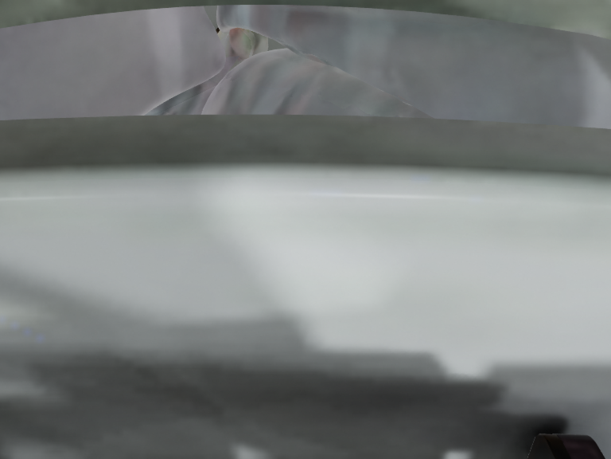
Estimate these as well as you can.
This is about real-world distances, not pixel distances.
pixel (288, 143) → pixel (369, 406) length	0.038 m
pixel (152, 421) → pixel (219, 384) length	0.013 m
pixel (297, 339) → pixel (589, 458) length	0.040 m
